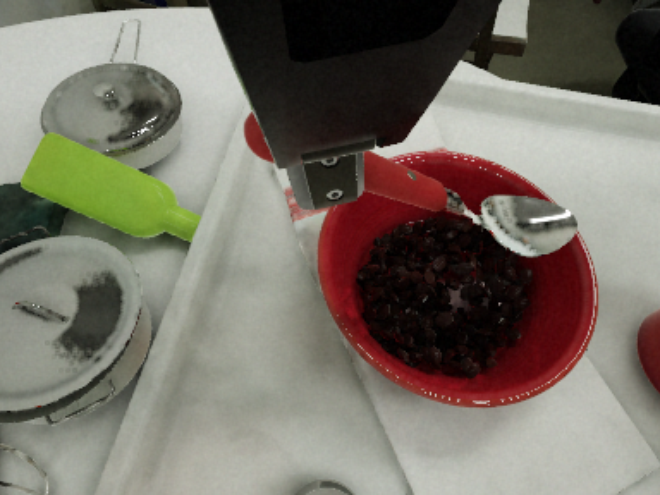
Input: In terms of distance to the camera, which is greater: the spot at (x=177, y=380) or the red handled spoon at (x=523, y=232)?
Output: It would be the spot at (x=177, y=380).
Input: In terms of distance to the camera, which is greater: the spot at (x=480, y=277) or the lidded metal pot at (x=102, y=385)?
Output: It would be the spot at (x=480, y=277).
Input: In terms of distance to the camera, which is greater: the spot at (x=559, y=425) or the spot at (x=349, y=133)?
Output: It would be the spot at (x=559, y=425).
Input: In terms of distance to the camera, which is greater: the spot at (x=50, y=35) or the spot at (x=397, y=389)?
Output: It would be the spot at (x=50, y=35).
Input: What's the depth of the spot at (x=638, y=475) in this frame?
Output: Depth: 0.221 metres.
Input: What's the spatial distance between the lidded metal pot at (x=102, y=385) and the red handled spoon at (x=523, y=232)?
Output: 0.245 metres or so.
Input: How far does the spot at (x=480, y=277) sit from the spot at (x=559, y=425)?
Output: The distance is about 0.102 metres.
